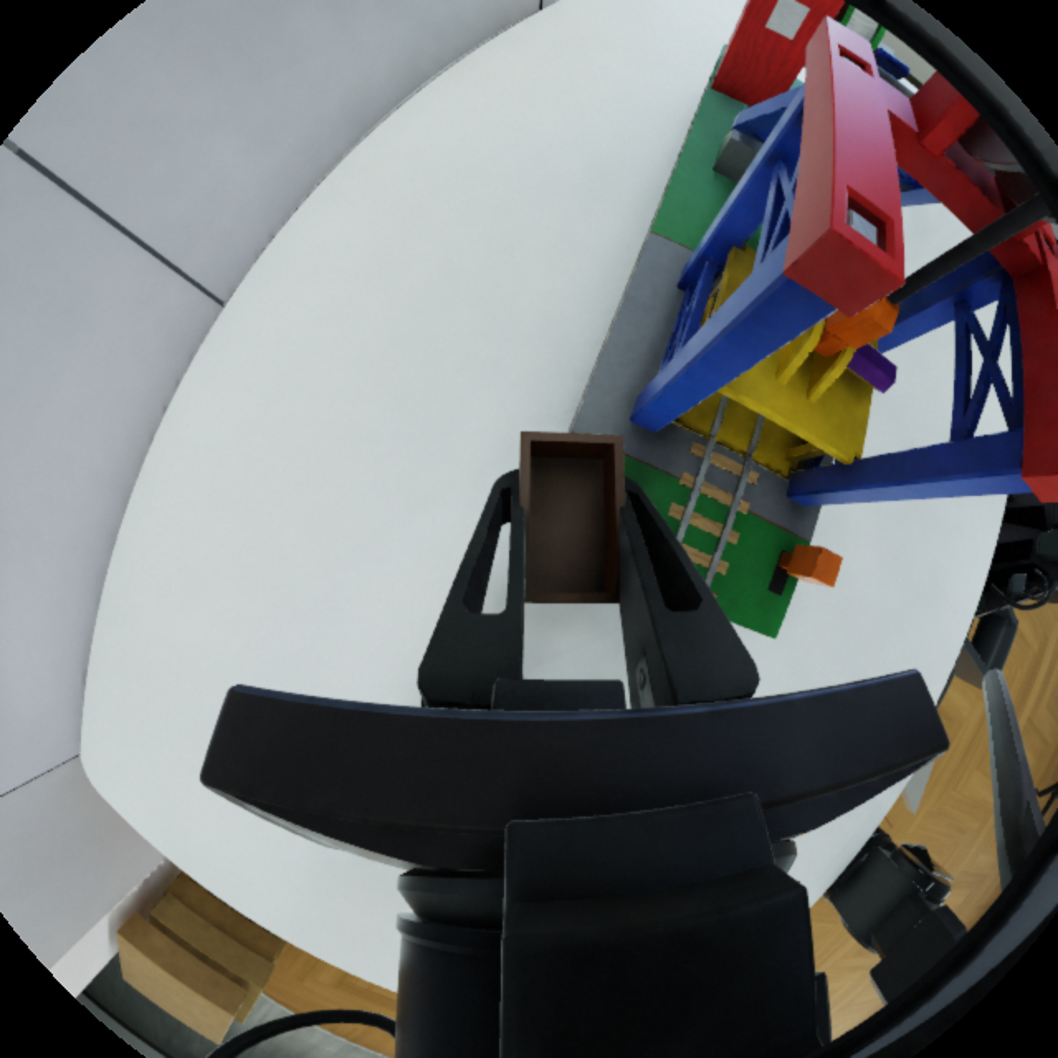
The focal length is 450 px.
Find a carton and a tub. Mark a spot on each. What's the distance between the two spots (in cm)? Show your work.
Carton: at (227, 918), depth ≈ 59.8 cm
Tub: at (576, 473), depth ≈ 12.3 cm
Offset in the image plane ≈ 117.9 cm
Depth offset = 59.8 - 12.3 = 47.5 cm
Straight-line distance = sqrt(offset in the image plane^2 + depth offset^2) = sqrt(117.9^2 + 47.5^2) = 127.1 cm
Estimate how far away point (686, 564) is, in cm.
9.0
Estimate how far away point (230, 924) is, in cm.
58.7
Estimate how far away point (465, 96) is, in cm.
21.4
